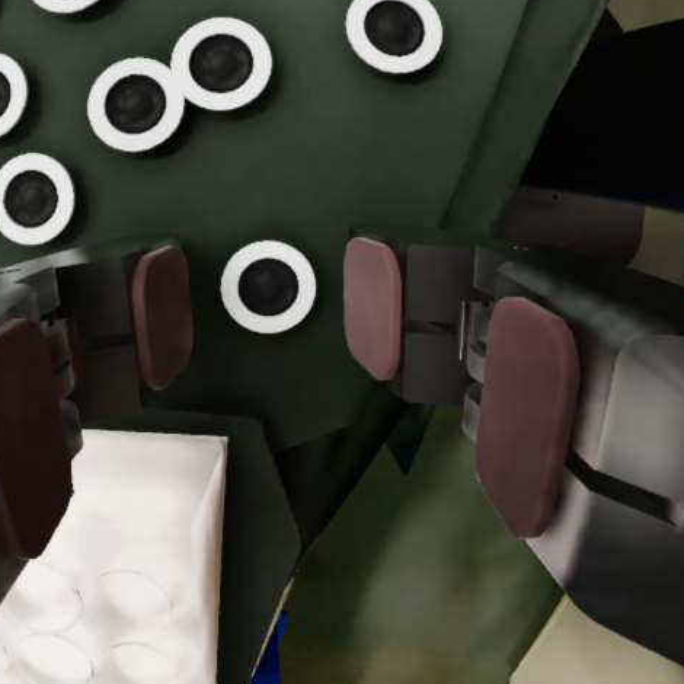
Operator: Let me know the depth of the spot at pixel (444, 272).
Robot: The distance between the lens and the spot at pixel (444, 272) is 4.3 inches.
Operator: need distance the spot at pixel (316, 104) to the spot at pixel (492, 323)
Robot: The real-world distance between the spot at pixel (316, 104) and the spot at pixel (492, 323) is approximately 4.0 inches.
Operator: What depth would a depth sensor at the camera report for the spot at pixel (492, 323)?
Robot: The spot at pixel (492, 323) is at a depth of 3.1 inches.
Operator: What distance is the spot at pixel (127, 320) from the camera at?
Robot: Seen from the camera, the spot at pixel (127, 320) lies at a depth of 4.2 inches.
Operator: Does the gap between the lens and the spot at pixel (421, 342) exceed 2 inches? Return a boolean.
Robot: true
Operator: quick q: the spot at pixel (462, 256) under 3 inches from the cam? Return a boolean.
Robot: false
Operator: depth of the spot at pixel (316, 104)
Robot: From where the picture was taken, the spot at pixel (316, 104) is about 6.0 inches away.
Operator: Along the viewing direction, how far away is the spot at pixel (239, 173)?
Robot: In this image, the depth of the spot at pixel (239, 173) is roughly 6.1 inches.
